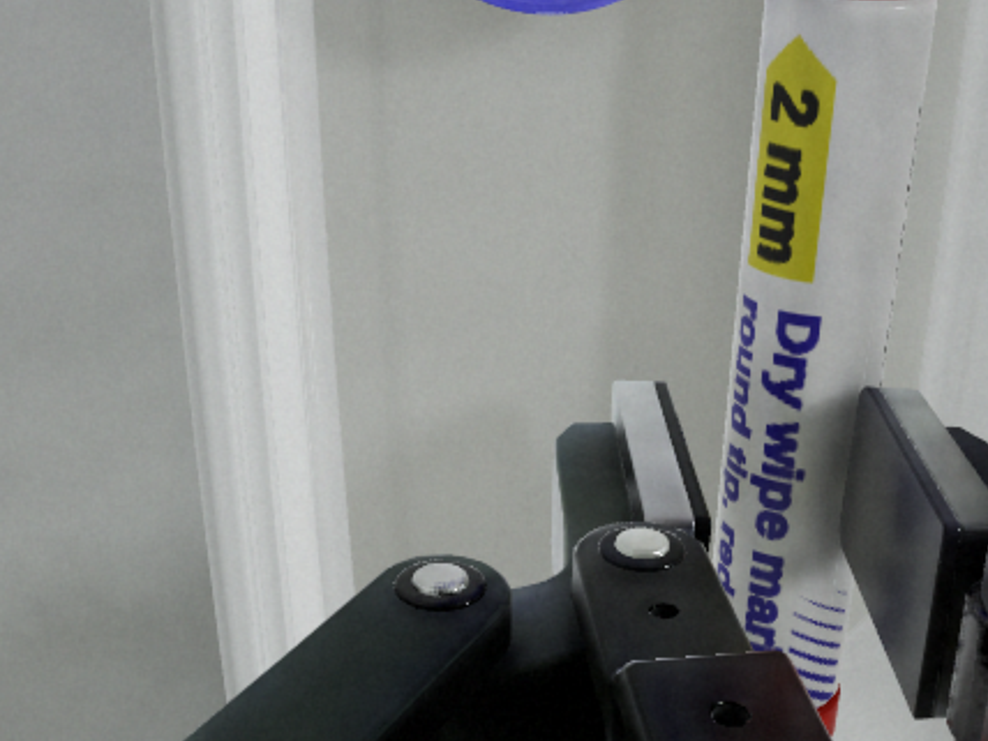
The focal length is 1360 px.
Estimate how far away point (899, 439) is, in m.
0.145
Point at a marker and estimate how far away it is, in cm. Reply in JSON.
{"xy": [820, 234], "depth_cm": 15.2}
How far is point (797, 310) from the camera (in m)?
0.156
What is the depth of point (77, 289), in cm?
15.4
